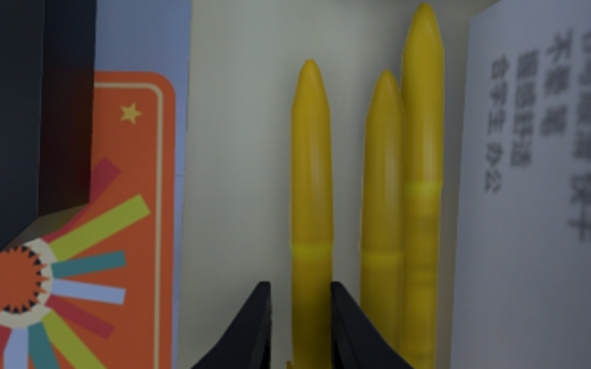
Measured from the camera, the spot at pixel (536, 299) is 9 cm away.
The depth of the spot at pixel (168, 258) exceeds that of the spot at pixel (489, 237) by 75 cm.
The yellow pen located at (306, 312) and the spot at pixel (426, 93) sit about 7 cm from each other.
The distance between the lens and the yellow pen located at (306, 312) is 10 cm.
